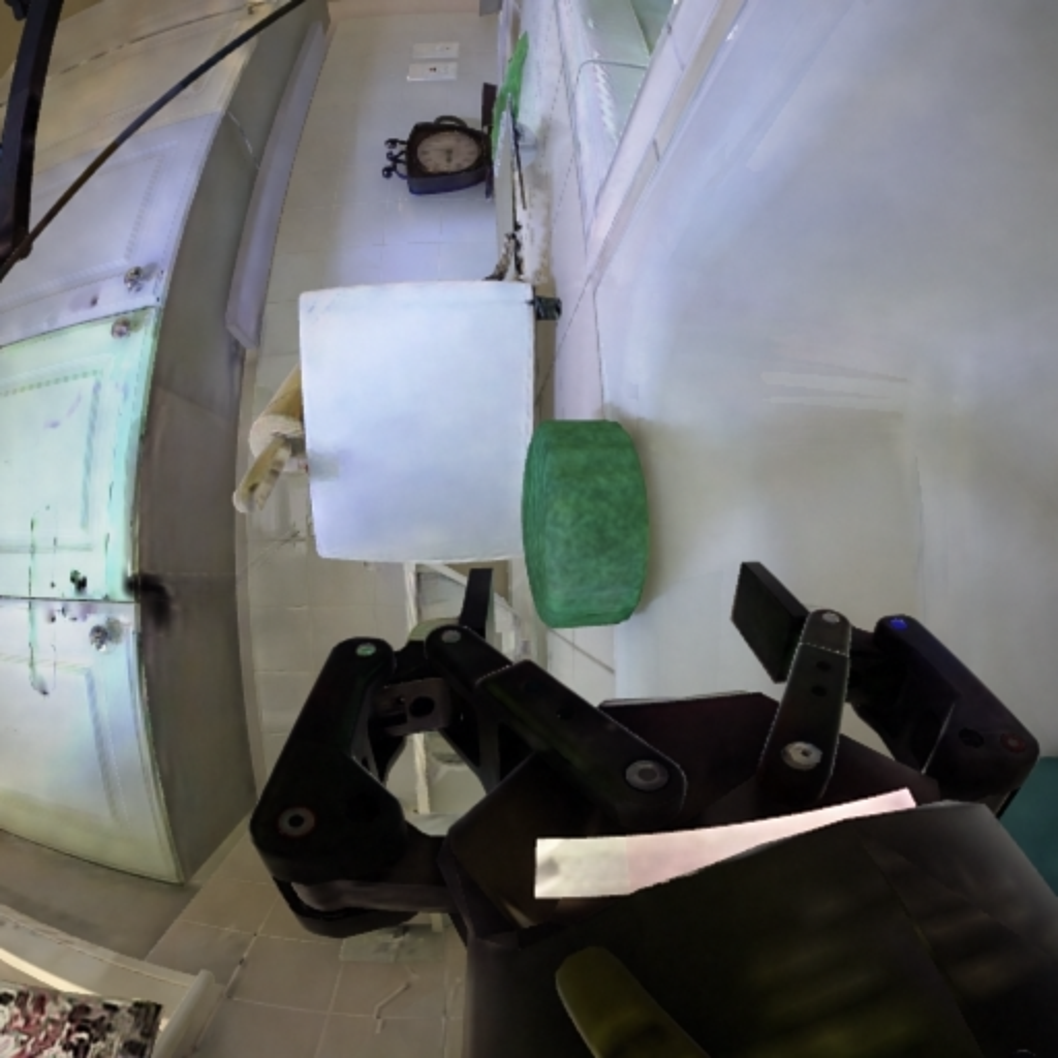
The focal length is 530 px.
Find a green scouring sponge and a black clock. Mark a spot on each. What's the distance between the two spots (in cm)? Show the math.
Green scouring sponge: at (598, 581), depth ≈ 20.3 cm
Black clock: at (426, 153), depth ≈ 82.8 cm
Gap in the image plane ≈ 78.1 cm
Depth gap = 82.8 - 20.3 = 62.5 cm
Total distance = √(gap in the image plane² + depth gap²) = √(78.1² + 62.5²) = 100.0 cm
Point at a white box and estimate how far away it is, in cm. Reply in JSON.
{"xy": [395, 385], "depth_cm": 38.3}
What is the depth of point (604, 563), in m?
0.201
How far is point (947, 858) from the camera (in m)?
0.029
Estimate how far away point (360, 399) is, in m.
0.384
